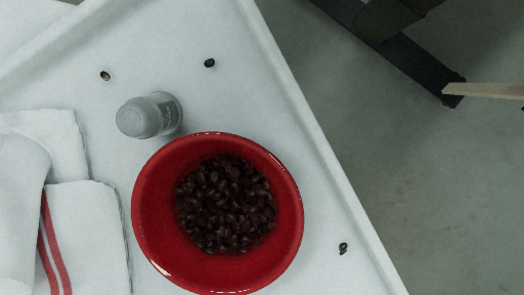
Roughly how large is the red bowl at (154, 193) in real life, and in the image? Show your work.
Real size ≈ 16.2 cm
Edges: (155, 152), (279, 276)
Apparent size = √((279 − 155)² + (276 − 152)²) = 175 px
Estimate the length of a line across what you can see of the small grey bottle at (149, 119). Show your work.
Real size ≈ 3.7 cm
Edges: (145, 95), (152, 137)
Apparent size = √((152 − 145)² + (137 − 95)²) = 43 px
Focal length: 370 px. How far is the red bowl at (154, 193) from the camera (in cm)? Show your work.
Distance = focal length × real size ÷ apparent size = 370 × 16.2 ÷ 175 = 34.3 cm
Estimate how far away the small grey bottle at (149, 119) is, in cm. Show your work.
Distance = focal length × real size ÷ apparent size = 370 × 3.7 ÷ 43 = 31.8 cm
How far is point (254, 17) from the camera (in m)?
0.323
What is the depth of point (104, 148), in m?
0.396
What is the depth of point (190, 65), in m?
0.363
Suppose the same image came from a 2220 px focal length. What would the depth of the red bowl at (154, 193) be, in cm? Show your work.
Distance = focal length × real size ÷ apparent size = 2220 × 16.2 ÷ 175 = 205.5 cm
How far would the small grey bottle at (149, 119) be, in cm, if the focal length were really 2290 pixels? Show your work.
Distance = focal length × real size ÷ apparent size = 2290 × 3.7 ÷ 43 = 197.0 cm
